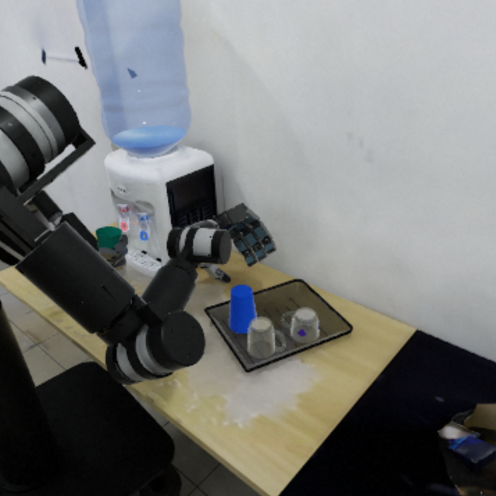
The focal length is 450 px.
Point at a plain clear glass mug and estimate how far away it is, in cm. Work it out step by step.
Pixel: (263, 335)
Opposite edges: (266, 317), (266, 359)
Size in the image = 359 - 317 = 42 px
True size ≈ 10.4 cm
Distance = focal length × true size / size in the image = 450 × 10.4 / 42 = 111.4 cm
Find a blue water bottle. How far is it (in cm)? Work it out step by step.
Pixel: (157, 102)
Opposite edges: (93, 75), (186, 66)
Size in the image = √((186 - 93)² + (75 - 66)²) = 93 px
True size ≈ 24.4 cm
Distance = focal length × true size / size in the image = 450 × 24.4 / 93 = 118.1 cm
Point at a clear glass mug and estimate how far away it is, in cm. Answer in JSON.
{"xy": [307, 320], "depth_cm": 112.4}
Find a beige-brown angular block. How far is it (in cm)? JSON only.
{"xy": [495, 424], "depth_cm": 82.8}
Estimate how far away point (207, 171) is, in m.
1.393
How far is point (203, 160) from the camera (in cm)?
136.8
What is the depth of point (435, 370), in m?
1.076
